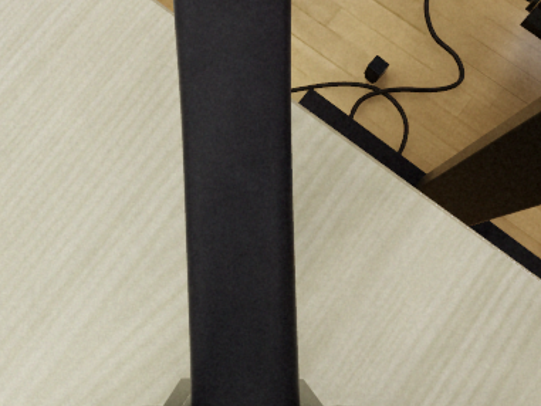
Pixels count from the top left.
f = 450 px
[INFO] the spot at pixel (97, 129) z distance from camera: 20 centimeters
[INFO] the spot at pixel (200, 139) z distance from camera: 10 centimeters
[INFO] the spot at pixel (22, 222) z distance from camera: 19 centimeters
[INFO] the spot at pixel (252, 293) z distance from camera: 10 centimeters
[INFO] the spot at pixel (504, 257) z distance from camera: 19 centimeters
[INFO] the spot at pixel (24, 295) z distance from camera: 18 centimeters
